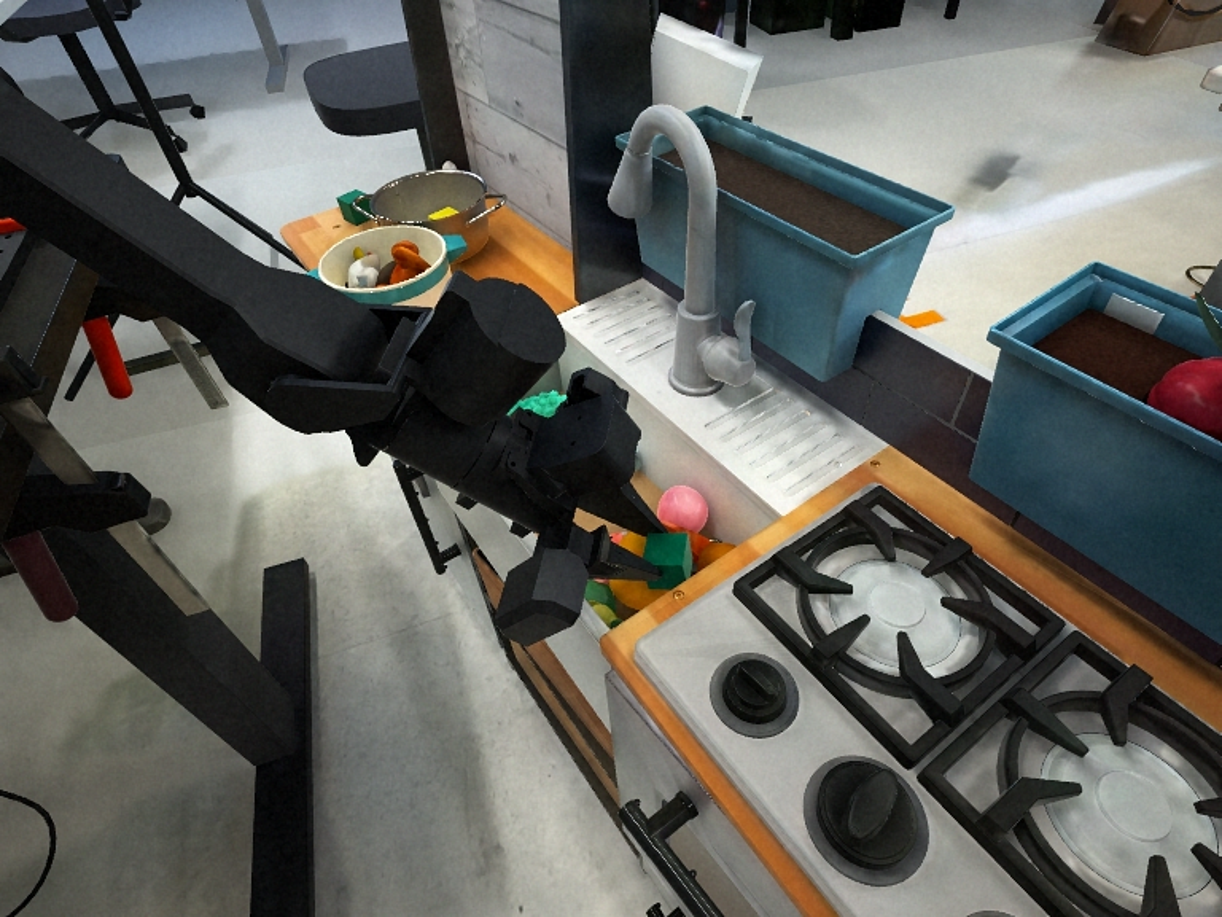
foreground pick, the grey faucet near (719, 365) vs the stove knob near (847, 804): the stove knob
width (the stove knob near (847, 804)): 0.05m
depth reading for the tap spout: 0.52m
